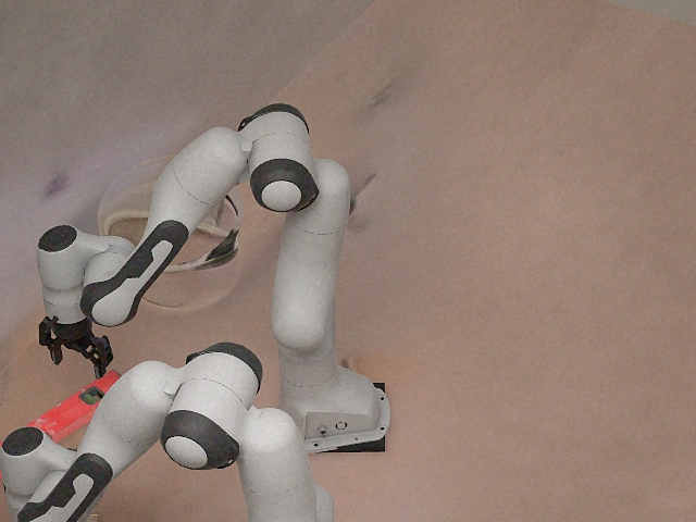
**distance camera the spot at (74, 317)
Use feet. Return JSON.**
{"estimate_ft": 11.8}

**If I'm looking through this camera, how far away is the spot at (56, 290)? Use feet. Return JSON.**
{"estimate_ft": 11.7}

**What distance is the spot at (243, 410) from the camera at? Use feet. Return JSON.**
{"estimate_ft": 9.8}

**quick q: the spot at (376, 405) under 6 ft from the cam? Return JSON.**
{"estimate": false}

**Could you estimate how far the spot at (47, 431) is from the camera? Use feet. Return JSON.**
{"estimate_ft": 12.6}

**So is the spot at (71, 288) further from the camera than 8 ft, would you say? Return JSON.**
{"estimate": true}

**How far is the spot at (234, 432) from me, looking through this camera? Use feet. Return JSON.**
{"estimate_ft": 9.7}

**Can you estimate how far the spot at (74, 317) is from the spot at (234, 432)? Use feet. Return JSON.**
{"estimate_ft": 2.4}

